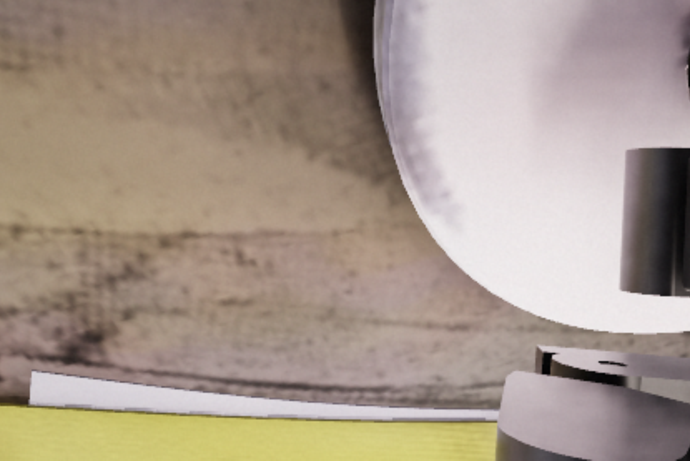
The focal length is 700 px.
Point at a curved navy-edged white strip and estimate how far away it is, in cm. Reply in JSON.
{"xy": [44, 385], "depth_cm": 17.4}
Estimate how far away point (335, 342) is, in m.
0.18
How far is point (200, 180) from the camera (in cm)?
14.7
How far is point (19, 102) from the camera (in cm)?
13.3
